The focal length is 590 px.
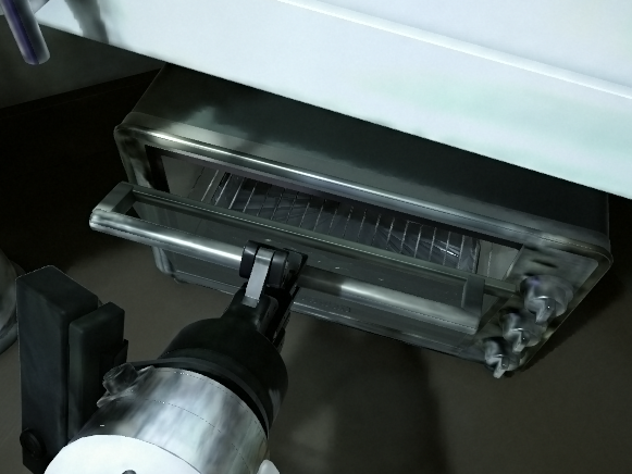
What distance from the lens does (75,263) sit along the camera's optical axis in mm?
751

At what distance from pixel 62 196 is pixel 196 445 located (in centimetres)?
64.0

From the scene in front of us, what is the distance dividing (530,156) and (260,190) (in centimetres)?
45.8

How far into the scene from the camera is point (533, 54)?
24.2 centimetres

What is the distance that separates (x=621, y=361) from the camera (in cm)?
70.7

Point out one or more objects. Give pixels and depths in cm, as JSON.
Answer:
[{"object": "toaster oven", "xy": [508, 284], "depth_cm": 45.8}]

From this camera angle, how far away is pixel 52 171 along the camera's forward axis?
83.1 cm

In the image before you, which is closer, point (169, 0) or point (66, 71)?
point (169, 0)

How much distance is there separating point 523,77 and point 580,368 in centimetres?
55.9

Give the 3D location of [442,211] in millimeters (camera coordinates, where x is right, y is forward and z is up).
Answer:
(104, 476, 21)

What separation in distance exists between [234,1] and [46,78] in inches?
22.54

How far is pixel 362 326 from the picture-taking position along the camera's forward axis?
671 mm

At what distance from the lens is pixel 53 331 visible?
293mm

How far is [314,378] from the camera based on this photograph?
2.230 feet

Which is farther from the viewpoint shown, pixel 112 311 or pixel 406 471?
pixel 406 471

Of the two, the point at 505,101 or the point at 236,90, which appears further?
the point at 236,90

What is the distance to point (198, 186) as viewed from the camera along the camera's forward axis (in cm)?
66.1

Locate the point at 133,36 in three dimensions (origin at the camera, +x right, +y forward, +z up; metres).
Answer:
(-0.095, 0.308, 0.104)
